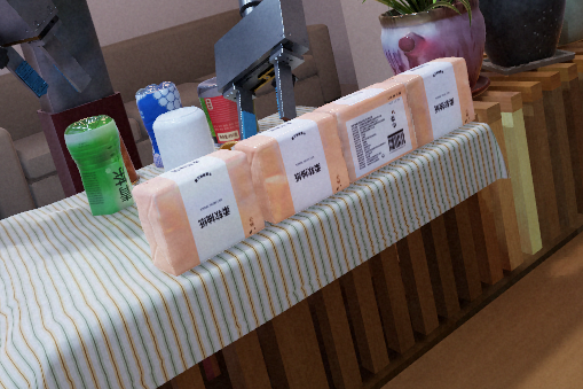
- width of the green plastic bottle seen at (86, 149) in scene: 5.7 cm
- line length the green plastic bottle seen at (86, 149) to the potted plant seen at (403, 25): 52.5 cm
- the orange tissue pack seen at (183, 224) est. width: 11.5 cm
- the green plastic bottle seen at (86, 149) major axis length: 13.2 cm
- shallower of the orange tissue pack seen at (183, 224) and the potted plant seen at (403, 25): the orange tissue pack
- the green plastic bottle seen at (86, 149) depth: 73.3 cm
